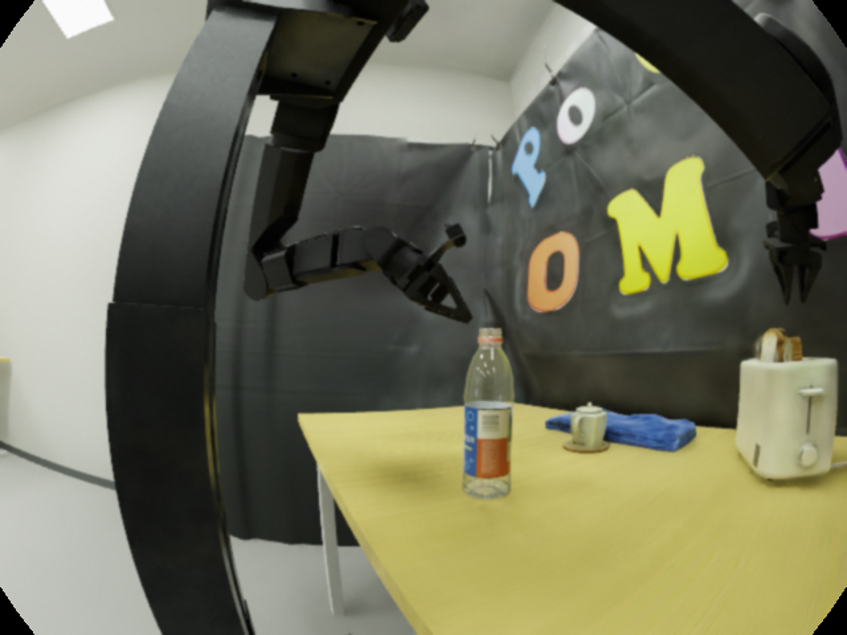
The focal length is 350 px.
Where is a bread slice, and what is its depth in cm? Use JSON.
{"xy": [776, 345], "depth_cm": 32.3}
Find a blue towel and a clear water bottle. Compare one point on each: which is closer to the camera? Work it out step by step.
Blue towel: at (659, 439), depth ≈ 51.1 cm
Clear water bottle: at (495, 402), depth ≈ 39.1 cm
Compare the depths: 39.1 < 51.1
Closer to the camera: clear water bottle
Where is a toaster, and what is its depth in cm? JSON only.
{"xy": [794, 392], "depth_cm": 24.3}
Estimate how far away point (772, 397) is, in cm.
27.3
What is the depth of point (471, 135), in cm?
202.6
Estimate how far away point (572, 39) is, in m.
1.350
